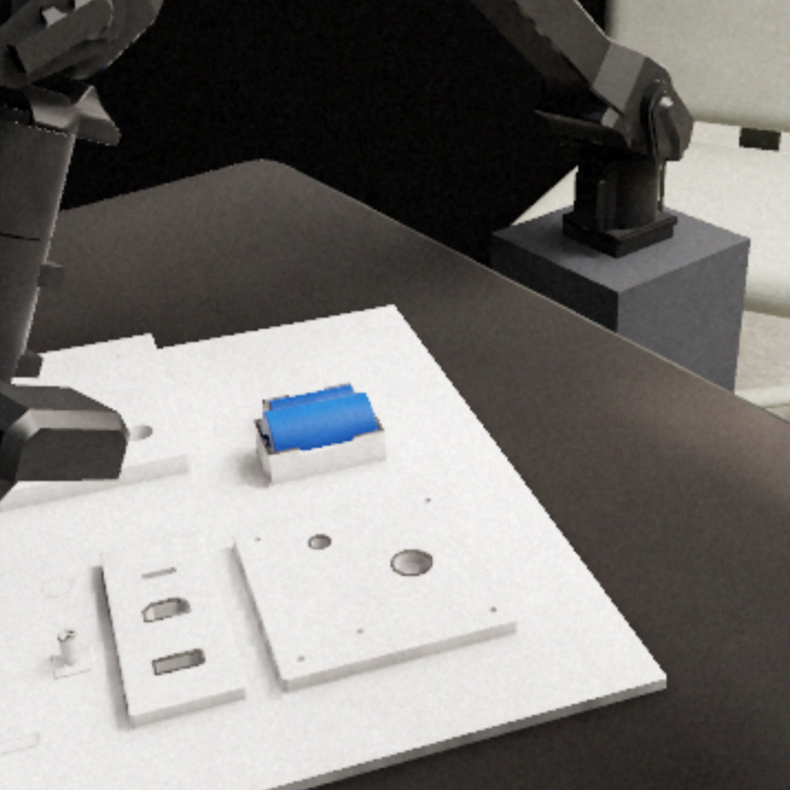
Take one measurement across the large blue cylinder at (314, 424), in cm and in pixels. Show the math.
Real size ≈ 6.3 cm
Endpoints: (262, 436), (374, 412)
Size in the image = √((374 − 262)² + (436 − 412)²) = 115 px
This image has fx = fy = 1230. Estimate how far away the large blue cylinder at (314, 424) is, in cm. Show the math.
Distance from the camera = focal length × real size / size in the image = 1230 × 6.3 / 115 = 67.4 cm
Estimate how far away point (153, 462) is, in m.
0.67
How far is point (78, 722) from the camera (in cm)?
52.2
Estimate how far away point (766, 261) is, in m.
1.69
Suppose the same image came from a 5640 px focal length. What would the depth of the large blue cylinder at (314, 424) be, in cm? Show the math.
Distance from the camera = focal length × real size / size in the image = 5640 × 6.3 / 115 = 309.0 cm
